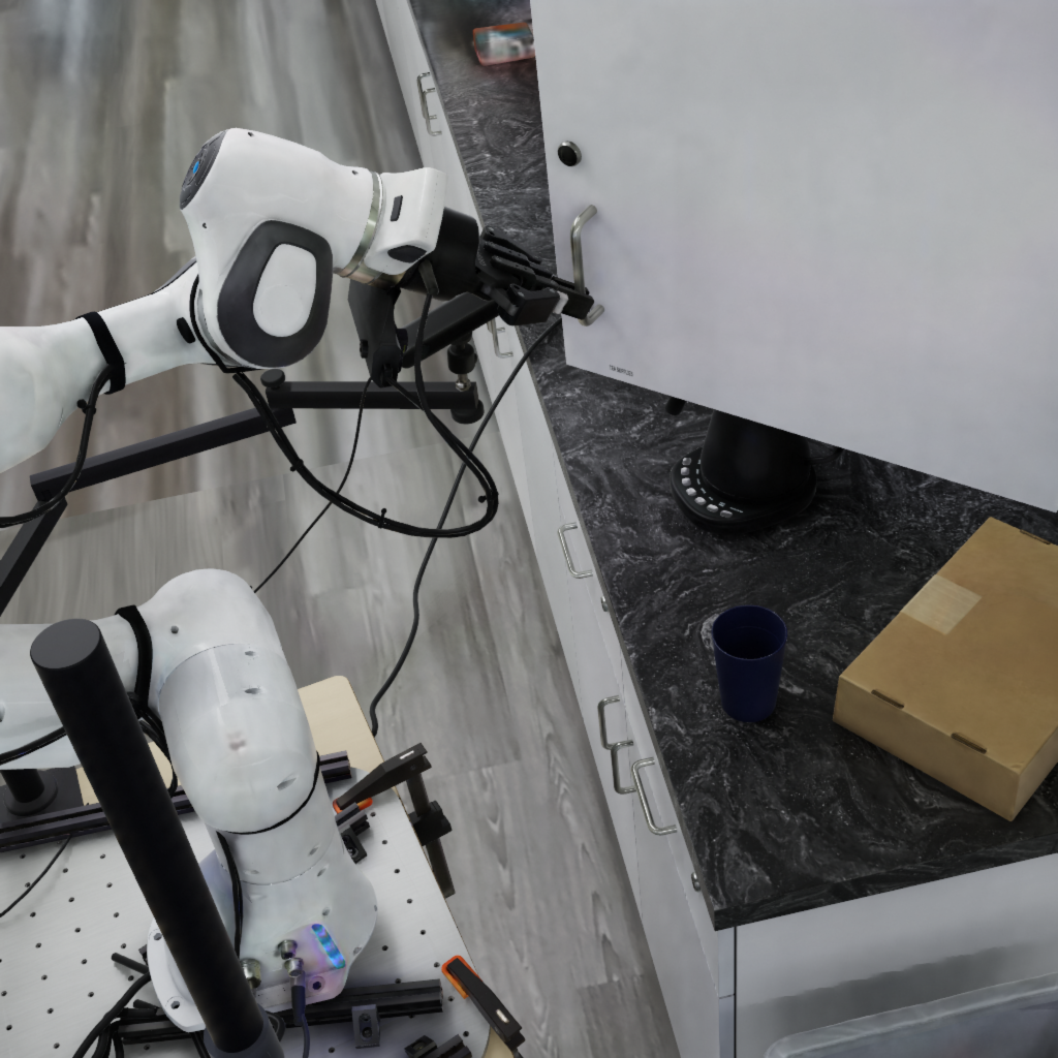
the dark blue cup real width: 0.07m
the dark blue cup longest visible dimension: 0.13m
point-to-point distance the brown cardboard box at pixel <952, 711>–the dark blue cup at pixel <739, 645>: 0.24m
